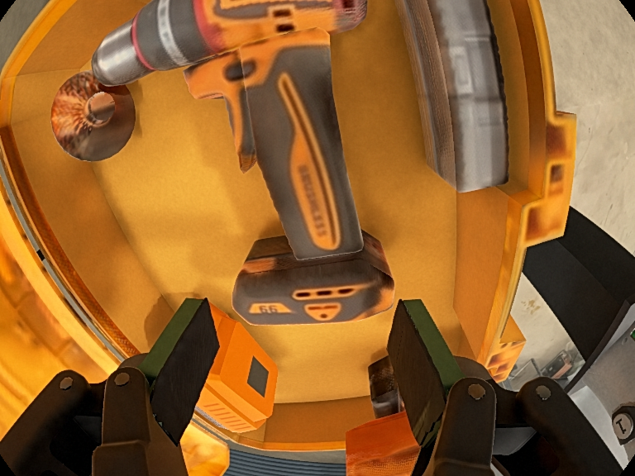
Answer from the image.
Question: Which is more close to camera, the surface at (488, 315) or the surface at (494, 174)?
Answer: surface at (494, 174)

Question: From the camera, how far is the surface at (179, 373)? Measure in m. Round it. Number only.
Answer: 0.06

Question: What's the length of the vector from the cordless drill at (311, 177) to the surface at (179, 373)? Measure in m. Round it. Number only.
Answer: 0.10

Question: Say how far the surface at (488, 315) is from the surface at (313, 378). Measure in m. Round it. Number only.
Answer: 0.23

